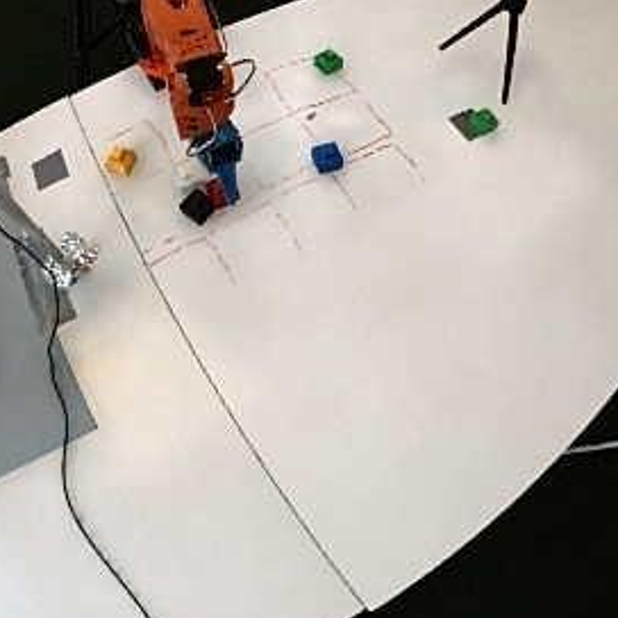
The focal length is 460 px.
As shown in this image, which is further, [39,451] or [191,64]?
[39,451]

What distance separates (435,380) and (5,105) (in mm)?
1925

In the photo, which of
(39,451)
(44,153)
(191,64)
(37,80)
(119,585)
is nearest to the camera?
(191,64)

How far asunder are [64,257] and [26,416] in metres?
0.193

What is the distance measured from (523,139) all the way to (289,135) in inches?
14.03

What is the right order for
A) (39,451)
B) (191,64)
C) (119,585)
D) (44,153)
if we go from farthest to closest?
(44,153)
(39,451)
(119,585)
(191,64)

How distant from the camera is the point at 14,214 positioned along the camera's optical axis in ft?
1.205

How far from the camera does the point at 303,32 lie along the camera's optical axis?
656mm

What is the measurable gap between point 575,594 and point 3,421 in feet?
4.930

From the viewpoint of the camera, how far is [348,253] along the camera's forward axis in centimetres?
53.7

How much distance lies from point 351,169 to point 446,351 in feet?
0.853

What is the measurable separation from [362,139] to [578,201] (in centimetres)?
33.4

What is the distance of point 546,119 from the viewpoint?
627 mm

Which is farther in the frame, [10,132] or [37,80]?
[37,80]

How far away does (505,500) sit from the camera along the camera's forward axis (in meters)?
0.457

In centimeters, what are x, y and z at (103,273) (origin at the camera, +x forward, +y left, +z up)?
(51.2, 24.5, 3.5)

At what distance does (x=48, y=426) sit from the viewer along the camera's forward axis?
451 millimetres

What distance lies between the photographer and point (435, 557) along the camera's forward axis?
43.6 centimetres

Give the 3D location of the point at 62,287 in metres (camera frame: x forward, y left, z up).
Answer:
(0.503, 0.297, 0.016)

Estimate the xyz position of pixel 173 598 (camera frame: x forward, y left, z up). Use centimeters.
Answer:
(41.0, 13.2, -31.4)

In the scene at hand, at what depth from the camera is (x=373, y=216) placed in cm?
55.4

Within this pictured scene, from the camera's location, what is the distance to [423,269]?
1.759ft

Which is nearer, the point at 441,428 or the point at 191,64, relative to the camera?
the point at 191,64
